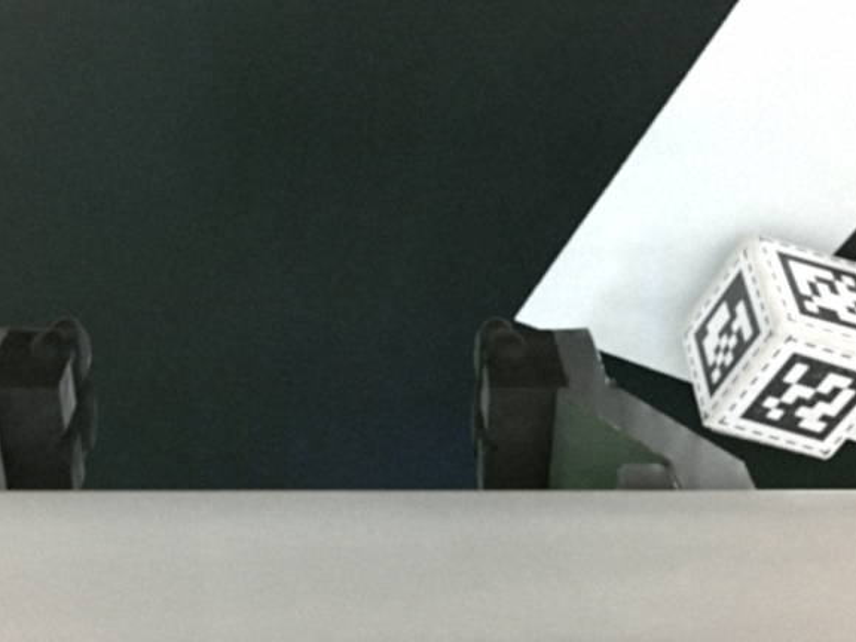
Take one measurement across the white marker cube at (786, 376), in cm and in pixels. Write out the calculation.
Actual span ≈ 4.1 cm
Endpoints: (766, 444), (823, 254)
Span in pixels = √((823 - 766)² + (444 - 254)²) = 198 px
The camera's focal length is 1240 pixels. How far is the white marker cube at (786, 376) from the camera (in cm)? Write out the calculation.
Depth = focal length × actual span / span in pixels = 1240 × 4.1 / 198 = 25.7 cm
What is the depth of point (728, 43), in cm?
22.7
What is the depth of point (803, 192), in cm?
24.8
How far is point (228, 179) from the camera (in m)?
0.251
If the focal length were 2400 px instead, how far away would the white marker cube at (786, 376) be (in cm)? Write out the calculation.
Depth = focal length × actual span / span in pixels = 2400 × 4.1 / 198 = 49.7 cm
